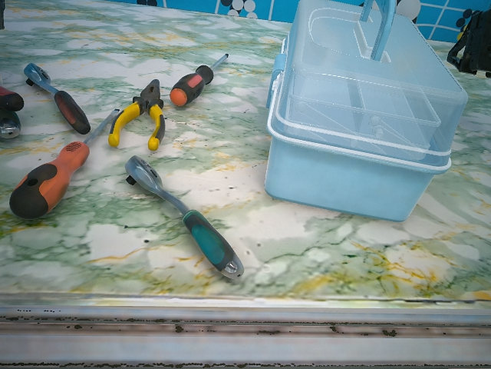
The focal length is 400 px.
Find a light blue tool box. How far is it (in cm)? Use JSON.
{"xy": [372, 134], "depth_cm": 31.3}
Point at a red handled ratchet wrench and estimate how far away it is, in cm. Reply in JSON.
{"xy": [71, 110], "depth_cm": 40.8}
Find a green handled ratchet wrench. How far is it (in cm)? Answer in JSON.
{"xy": [222, 258], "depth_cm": 28.2}
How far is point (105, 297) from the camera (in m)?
0.267
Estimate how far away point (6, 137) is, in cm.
37.6
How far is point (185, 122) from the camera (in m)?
0.462
